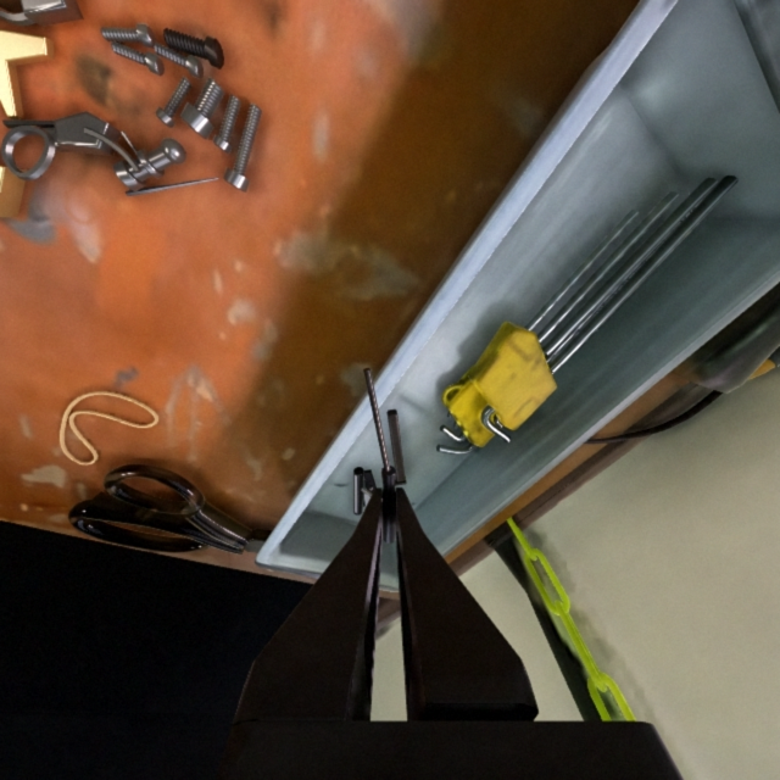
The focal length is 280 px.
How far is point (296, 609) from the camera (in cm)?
6.3
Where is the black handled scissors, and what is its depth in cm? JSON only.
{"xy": [94, 513], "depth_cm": 18.8}
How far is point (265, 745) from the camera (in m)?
0.043
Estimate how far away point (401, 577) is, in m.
0.104
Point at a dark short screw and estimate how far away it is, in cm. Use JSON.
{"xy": [174, 39], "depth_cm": 9.2}
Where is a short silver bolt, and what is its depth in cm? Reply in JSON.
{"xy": [204, 129], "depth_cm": 10.3}
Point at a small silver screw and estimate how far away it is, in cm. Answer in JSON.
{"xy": [122, 33], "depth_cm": 9.2}
